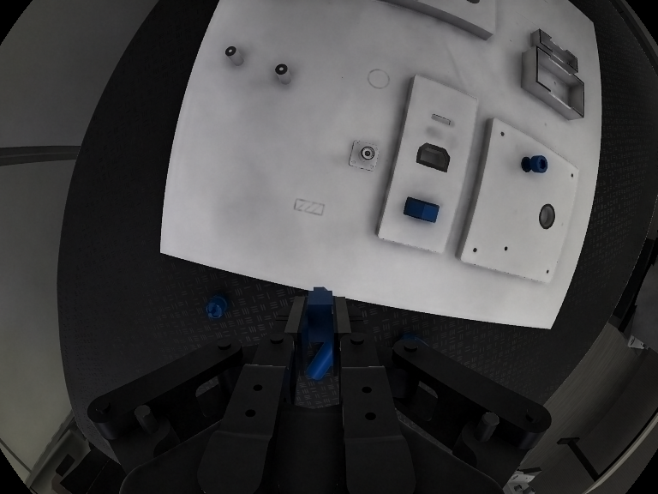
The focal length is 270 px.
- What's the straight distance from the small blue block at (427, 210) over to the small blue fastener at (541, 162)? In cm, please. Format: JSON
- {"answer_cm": 10.5}
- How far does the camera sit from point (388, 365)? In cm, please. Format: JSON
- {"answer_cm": 8.2}
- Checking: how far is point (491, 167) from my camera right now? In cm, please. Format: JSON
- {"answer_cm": 16.1}
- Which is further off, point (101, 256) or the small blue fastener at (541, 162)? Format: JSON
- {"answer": "point (101, 256)"}
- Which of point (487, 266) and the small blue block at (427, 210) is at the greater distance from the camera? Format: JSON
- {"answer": "point (487, 266)"}
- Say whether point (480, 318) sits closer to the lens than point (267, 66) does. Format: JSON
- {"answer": false}
